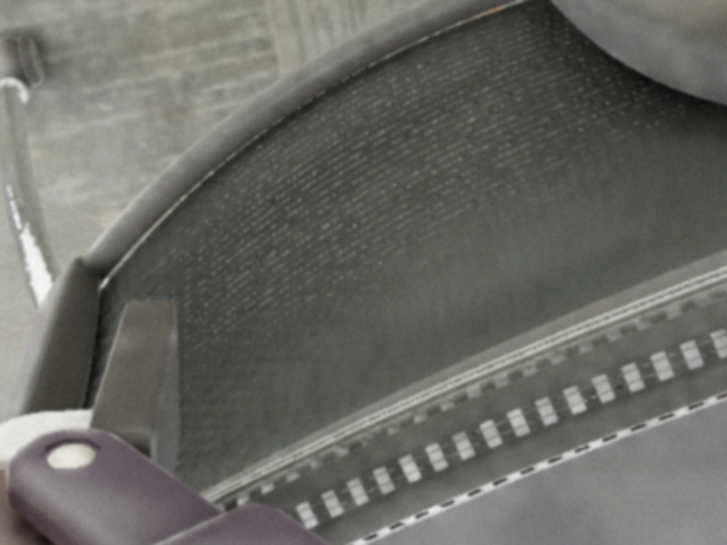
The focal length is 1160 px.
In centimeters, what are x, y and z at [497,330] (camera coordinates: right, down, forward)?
(3.5, 1.5, 30.8)

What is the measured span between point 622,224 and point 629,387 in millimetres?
240

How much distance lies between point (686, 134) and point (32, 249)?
537 millimetres

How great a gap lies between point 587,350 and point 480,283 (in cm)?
25.2

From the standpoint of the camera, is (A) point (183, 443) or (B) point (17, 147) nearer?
(A) point (183, 443)

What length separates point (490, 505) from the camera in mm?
679

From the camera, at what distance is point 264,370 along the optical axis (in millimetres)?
425

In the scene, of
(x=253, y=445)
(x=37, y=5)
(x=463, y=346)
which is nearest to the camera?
(x=463, y=346)

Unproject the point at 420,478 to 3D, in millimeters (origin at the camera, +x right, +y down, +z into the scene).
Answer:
(6, 23, 129)

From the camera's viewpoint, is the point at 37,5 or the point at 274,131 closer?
the point at 274,131

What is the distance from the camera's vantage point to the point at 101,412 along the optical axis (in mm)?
124

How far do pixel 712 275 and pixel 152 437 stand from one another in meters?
0.065

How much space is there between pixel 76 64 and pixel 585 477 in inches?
23.93

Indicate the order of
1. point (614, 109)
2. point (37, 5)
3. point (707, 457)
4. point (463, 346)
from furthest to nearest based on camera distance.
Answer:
point (37, 5), point (707, 457), point (614, 109), point (463, 346)

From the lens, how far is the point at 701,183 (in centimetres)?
36.7

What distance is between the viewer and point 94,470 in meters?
0.107

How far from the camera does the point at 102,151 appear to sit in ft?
3.503

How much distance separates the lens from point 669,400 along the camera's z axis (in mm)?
124

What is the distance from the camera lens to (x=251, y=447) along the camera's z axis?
1.171ft

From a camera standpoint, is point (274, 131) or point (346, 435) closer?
point (346, 435)

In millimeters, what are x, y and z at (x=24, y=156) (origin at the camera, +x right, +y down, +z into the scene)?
(-262, -90, 889)

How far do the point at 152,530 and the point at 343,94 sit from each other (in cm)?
49.7

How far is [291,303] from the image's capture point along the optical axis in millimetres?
462
